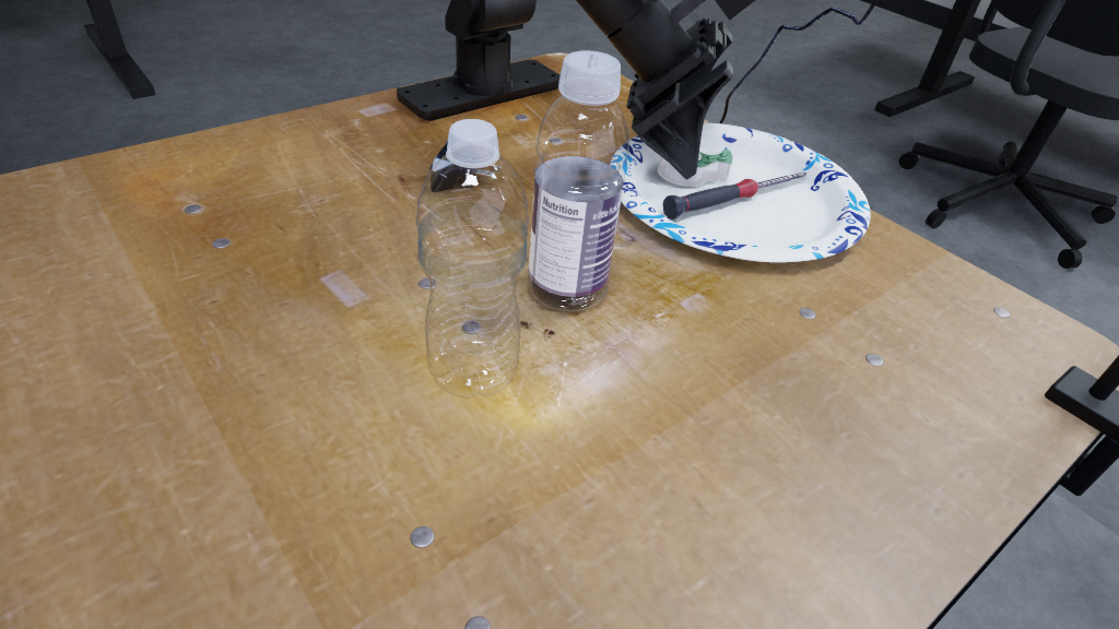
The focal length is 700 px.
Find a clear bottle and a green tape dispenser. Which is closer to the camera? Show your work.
Clear bottle: pixel (485, 226), depth ≈ 38.2 cm
Green tape dispenser: pixel (713, 167), depth ≈ 70.7 cm
Compare the depths: 38.2 < 70.7
Answer: clear bottle
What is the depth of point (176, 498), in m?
0.404
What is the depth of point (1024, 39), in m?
1.995
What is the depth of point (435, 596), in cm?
37.3
